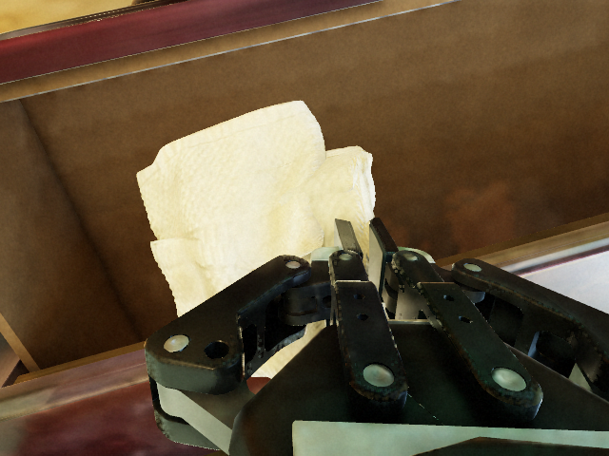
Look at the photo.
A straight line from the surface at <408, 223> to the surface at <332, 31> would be 25.2 cm long.
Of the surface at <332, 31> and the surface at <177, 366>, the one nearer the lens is the surface at <177, 366>.
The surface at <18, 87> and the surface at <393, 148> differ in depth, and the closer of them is the surface at <18, 87>.
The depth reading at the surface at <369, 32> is 37.9 cm.
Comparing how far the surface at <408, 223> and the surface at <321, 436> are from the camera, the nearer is the surface at <321, 436>.
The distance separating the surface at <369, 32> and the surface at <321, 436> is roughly 40.0 cm.
